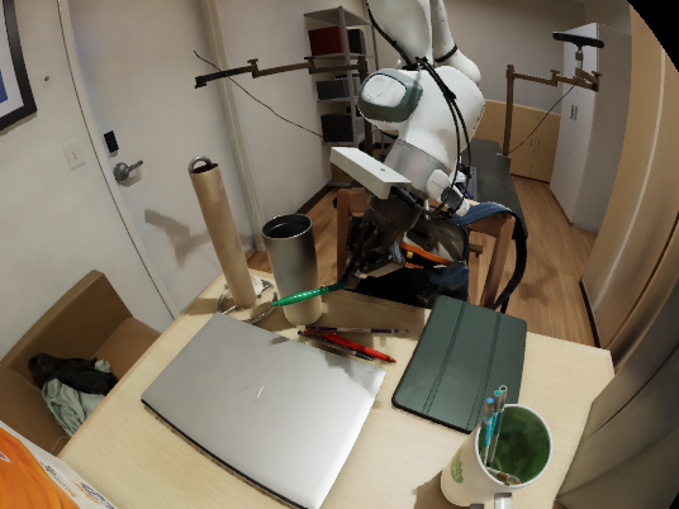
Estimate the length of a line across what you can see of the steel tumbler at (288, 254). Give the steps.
Real size ≈ 7.5 cm
Edge pixels: (268, 260), (315, 247)
Apparent size = sqrt((315 - 268)^2 + (260 - 247)^2) = 49 px
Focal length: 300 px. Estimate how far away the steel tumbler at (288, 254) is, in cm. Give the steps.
Depth = focal length * real size / apparent size = 300 * 7.5 / 49 = 45.9 cm
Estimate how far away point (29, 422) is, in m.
0.508
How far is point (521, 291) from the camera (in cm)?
149.4
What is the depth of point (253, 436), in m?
0.363
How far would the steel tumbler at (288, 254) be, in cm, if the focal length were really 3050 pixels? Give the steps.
Depth = focal length * real size / apparent size = 3050 * 7.5 / 49 = 466.8 cm
